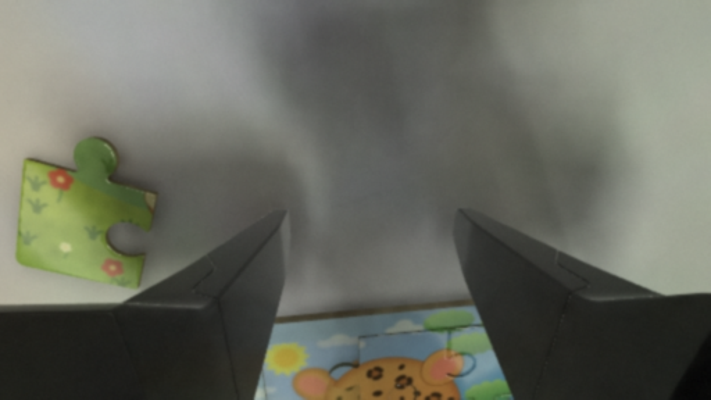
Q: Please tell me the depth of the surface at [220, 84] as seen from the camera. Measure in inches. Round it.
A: 5 inches.
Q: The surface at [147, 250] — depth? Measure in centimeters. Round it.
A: 14 centimeters.
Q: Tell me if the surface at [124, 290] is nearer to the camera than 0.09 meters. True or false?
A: False.
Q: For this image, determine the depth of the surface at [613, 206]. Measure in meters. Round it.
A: 0.16 meters.
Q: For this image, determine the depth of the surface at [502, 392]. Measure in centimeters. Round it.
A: 18 centimeters.
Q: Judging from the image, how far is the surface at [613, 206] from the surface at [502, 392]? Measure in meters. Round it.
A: 0.10 meters.
